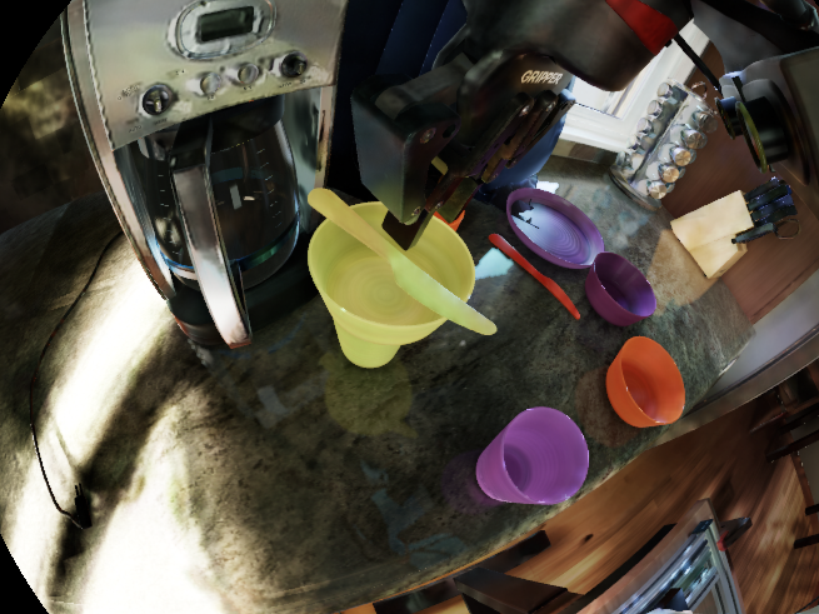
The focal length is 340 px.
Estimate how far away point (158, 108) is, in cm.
10.5
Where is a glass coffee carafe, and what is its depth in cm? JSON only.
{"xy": [229, 186], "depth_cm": 20.2}
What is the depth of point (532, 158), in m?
0.529
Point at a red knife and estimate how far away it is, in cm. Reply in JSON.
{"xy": [532, 270], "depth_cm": 45.5}
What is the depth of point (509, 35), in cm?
7.1
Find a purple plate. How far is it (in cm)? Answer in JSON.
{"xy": [573, 239], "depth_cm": 53.7}
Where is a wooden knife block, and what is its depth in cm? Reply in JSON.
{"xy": [712, 235], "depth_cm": 61.3}
